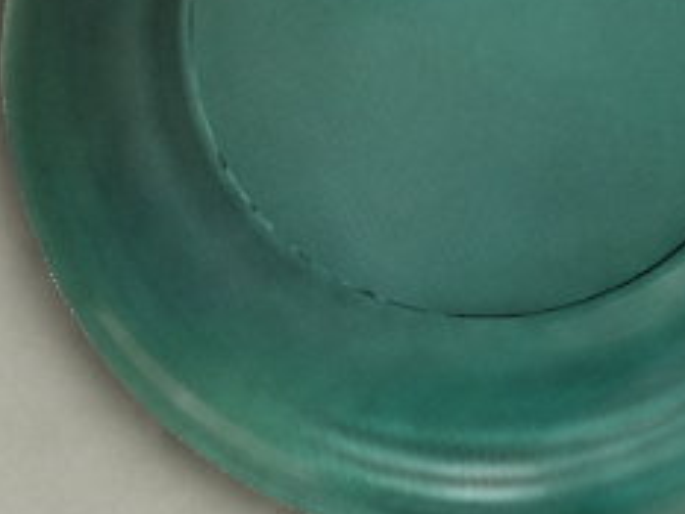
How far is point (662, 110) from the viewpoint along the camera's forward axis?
0.352m

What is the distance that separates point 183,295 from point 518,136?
0.064 meters

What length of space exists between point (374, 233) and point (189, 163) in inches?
1.35

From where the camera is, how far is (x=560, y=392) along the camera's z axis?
35.0 centimetres

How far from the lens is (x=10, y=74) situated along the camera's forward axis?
0.374 metres

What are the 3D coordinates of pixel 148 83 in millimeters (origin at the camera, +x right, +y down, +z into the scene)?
(-34, -30, 358)

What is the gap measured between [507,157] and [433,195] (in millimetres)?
14

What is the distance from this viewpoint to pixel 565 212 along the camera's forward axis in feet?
1.149

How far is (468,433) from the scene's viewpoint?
35.2 centimetres

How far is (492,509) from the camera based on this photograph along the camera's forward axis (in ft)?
1.176

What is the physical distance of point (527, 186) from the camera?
351 mm

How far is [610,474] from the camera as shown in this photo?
1.168 feet

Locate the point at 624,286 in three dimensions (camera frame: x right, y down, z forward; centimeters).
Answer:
(4.7, 0.5, 34.7)

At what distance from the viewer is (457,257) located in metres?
0.350

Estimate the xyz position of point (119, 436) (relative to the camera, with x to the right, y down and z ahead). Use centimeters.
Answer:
(-4.1, 3.3, 37.4)
